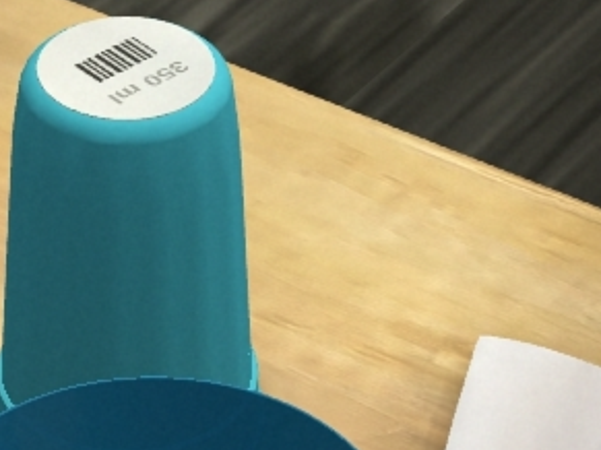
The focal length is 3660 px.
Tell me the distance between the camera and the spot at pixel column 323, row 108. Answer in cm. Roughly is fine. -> 111 centimetres
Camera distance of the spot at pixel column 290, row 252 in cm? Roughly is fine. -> 105 centimetres
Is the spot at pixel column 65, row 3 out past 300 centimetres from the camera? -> no
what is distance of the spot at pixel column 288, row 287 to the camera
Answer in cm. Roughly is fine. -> 104 centimetres
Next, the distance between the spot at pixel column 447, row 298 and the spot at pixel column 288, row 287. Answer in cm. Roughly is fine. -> 5 centimetres
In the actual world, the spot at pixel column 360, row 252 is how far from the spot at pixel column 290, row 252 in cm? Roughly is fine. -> 2 centimetres
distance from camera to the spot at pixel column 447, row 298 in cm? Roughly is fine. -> 104 centimetres
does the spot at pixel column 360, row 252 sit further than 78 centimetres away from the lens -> yes
